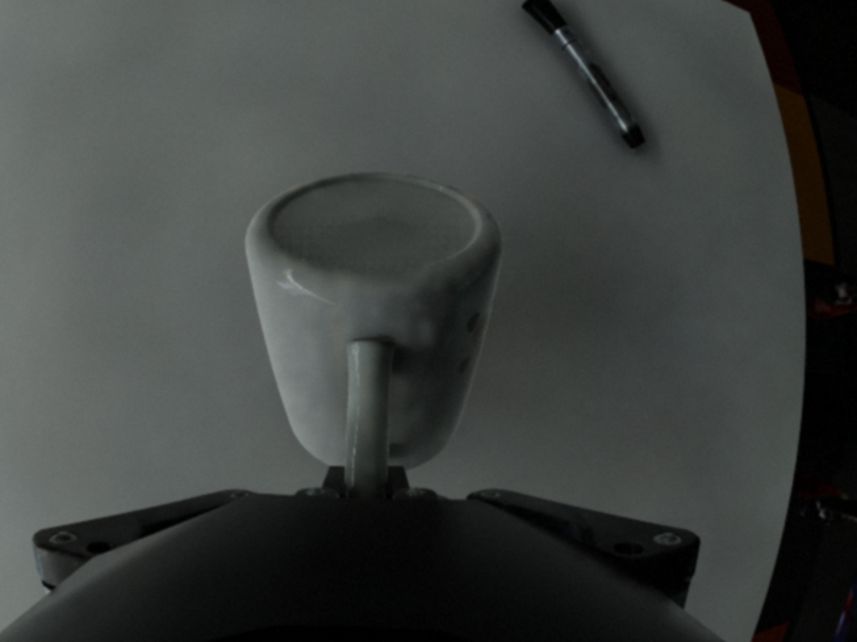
Q: Sideways distance, fingertips to the pen at pixel (611,101), in millimeters?
A: 161 mm to the right
Q: For the gripper to line up with the pen at pixel (611,101), what vertical move in the gripper's own frame is needed, in millimeters?
A: 219 mm up
Q: The pen at pixel (611,101): how far in front of the fingers, along the direction the hand points, in millimeters?
A: 92 mm
